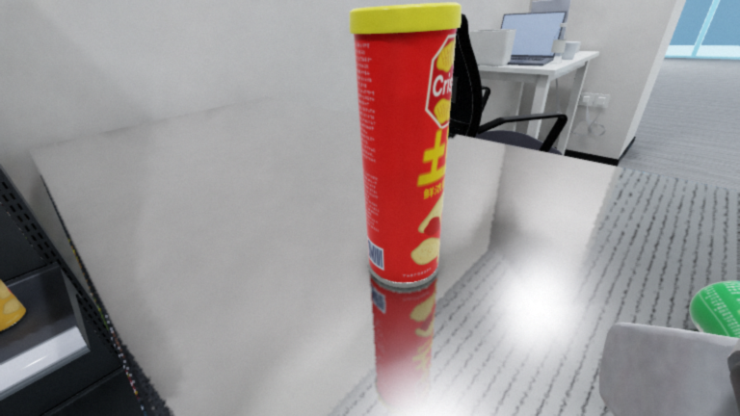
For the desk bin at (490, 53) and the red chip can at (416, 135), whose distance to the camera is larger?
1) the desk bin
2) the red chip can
1
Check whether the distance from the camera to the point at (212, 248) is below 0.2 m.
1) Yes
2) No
2
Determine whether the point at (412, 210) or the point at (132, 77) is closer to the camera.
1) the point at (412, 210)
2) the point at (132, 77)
1
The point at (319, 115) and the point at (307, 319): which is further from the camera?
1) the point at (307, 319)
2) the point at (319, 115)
2
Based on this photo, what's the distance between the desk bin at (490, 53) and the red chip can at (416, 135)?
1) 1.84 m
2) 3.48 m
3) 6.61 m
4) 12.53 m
1
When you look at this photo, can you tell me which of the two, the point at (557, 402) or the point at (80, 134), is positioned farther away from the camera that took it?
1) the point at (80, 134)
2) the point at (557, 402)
1
